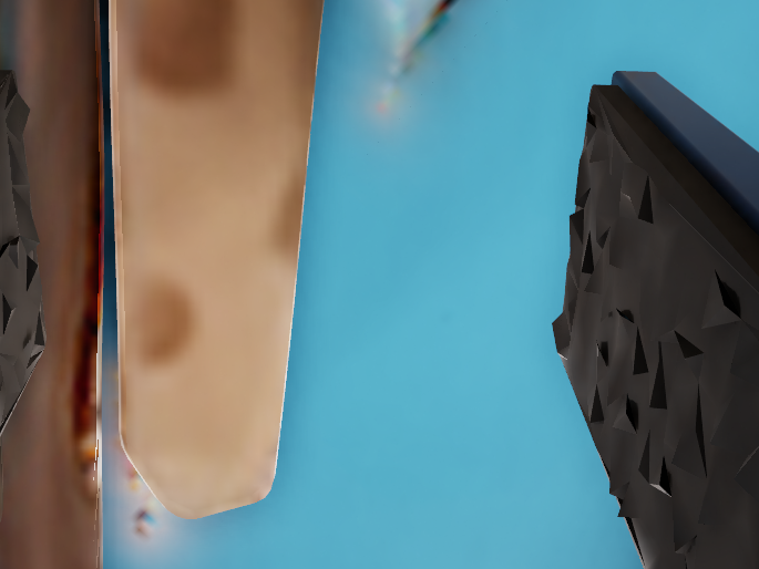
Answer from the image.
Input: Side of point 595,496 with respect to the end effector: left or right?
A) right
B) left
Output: A
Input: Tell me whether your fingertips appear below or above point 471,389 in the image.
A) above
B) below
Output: A
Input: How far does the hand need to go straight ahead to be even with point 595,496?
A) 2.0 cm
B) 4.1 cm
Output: A
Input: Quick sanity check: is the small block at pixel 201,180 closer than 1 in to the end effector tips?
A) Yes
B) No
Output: A
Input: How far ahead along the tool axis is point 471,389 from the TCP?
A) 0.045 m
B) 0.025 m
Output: B
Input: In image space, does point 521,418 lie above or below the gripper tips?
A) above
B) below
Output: B
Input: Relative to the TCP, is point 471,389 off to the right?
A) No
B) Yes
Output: B
